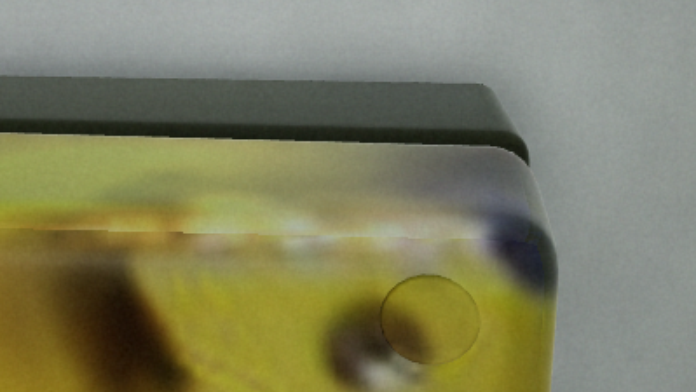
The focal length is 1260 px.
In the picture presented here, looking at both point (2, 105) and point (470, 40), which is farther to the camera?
point (470, 40)

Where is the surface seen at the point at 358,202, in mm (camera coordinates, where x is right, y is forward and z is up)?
(1, 105, -1)

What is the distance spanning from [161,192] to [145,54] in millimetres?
56

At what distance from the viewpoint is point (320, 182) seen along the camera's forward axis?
0.110m

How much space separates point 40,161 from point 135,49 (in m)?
0.047

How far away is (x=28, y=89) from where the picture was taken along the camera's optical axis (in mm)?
139

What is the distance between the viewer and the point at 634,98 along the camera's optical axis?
160 mm

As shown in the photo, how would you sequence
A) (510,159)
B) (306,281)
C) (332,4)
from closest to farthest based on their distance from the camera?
(306,281)
(510,159)
(332,4)

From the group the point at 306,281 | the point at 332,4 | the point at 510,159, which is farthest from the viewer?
the point at 332,4

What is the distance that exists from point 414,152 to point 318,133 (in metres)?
0.012

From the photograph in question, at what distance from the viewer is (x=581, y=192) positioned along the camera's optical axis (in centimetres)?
16.3

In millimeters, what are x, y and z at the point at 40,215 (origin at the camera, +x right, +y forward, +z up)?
(-24, 100, -2)

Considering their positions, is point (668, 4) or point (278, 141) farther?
point (668, 4)

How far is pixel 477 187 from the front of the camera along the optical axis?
111 mm

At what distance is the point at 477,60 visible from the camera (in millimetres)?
159

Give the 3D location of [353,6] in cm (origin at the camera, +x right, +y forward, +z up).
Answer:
(0.1, 15.6, 2.3)

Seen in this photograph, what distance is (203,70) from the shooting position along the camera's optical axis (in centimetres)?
15.8

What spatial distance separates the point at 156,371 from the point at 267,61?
0.214 ft

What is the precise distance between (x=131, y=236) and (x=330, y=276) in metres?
0.016

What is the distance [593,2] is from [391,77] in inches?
1.03

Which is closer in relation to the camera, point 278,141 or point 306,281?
point 306,281

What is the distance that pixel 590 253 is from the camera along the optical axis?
0.543ft

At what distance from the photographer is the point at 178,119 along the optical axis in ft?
0.426
